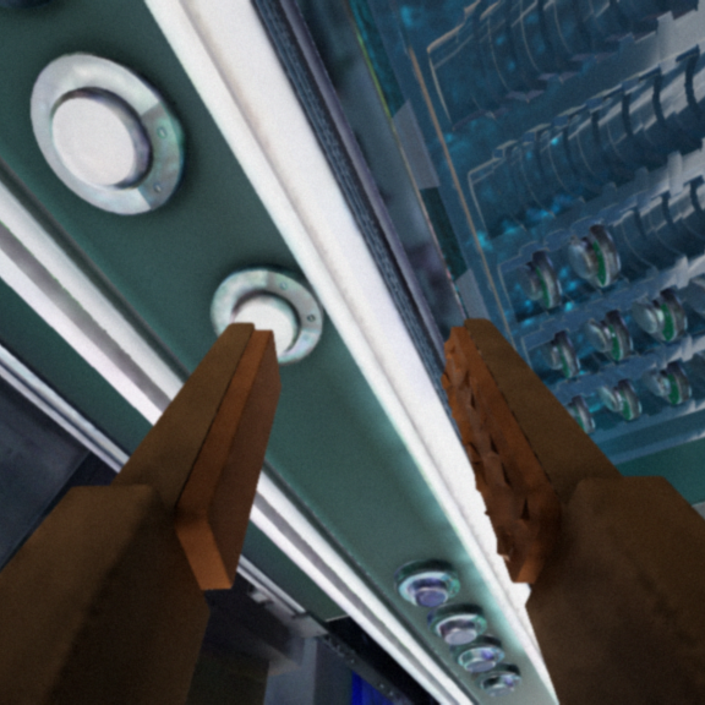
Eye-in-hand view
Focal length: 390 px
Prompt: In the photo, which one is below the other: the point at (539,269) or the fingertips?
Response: In the photo, the fingertips are below the point at (539,269).

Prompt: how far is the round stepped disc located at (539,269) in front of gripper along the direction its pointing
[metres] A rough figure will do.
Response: It's 0.11m.

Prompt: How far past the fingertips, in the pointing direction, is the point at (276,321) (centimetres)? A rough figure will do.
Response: The point at (276,321) is 4cm ahead.

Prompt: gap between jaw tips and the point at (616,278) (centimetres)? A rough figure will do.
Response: The gap is 17cm.

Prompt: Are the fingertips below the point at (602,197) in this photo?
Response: Yes.

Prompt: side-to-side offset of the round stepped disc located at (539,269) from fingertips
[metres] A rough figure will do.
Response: I'd say 0.08m to the right.

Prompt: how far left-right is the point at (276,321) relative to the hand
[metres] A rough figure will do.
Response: My estimate is 0.02m to the left.

